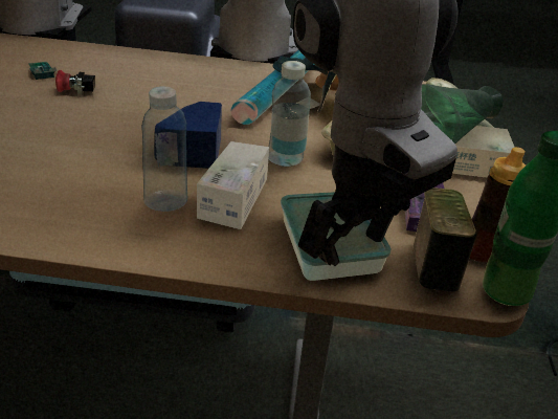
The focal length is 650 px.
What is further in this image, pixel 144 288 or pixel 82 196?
pixel 82 196

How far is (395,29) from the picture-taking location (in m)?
0.58

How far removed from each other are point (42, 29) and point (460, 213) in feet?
3.32

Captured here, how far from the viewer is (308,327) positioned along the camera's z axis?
47.76 inches

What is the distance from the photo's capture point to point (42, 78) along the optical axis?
1.19m

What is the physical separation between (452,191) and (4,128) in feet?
2.30

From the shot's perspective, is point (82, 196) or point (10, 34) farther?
point (10, 34)

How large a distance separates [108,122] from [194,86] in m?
0.21

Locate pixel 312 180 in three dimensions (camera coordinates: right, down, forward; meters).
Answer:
(0.050, -0.043, 0.965)

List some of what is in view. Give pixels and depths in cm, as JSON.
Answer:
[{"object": "green soda bottle", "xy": [520, 230], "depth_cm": 69.4}, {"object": "white box", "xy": [235, 190], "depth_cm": 82.5}, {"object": "dark tin", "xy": [449, 230], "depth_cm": 73.8}, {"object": "clear water bottle", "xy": [162, 122], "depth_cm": 78.7}, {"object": "blue film roll", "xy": [244, 111], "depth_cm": 108.0}]

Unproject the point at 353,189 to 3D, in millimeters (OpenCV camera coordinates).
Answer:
(79, -22, 683)

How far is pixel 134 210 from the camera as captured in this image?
2.855ft

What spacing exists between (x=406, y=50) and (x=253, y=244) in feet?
1.11

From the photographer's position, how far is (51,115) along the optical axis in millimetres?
1076

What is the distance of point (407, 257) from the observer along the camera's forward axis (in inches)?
32.63

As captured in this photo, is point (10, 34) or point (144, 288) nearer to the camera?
point (144, 288)

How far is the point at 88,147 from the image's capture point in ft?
3.28

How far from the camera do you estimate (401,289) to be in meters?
0.78
